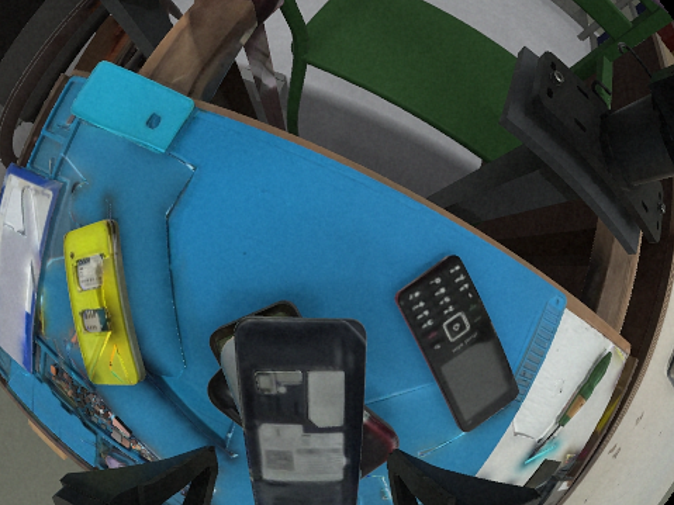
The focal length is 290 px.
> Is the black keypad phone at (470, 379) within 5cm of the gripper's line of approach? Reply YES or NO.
NO
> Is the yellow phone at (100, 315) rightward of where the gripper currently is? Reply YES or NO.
NO
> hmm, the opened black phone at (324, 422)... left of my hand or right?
right
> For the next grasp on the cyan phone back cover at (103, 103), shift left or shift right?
left
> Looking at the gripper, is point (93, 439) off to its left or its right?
left
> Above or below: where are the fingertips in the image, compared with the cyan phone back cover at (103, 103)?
below
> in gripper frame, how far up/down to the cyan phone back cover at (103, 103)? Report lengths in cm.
up: 22.3cm
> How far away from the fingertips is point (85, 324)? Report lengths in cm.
18.3cm
